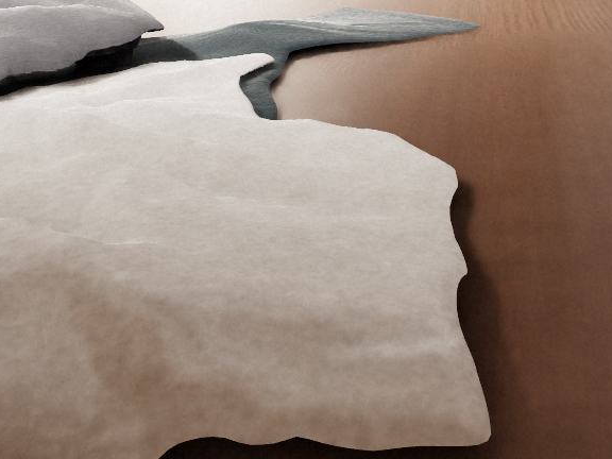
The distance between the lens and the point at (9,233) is 0.14 m.
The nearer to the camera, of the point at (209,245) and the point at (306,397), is the point at (306,397).
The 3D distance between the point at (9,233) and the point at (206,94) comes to 0.15 m.
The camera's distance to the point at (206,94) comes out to 0.29 m.
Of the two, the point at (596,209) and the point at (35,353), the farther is the point at (596,209).
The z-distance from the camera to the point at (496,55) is 0.33 m.
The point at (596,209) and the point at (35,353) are 0.12 m apart.
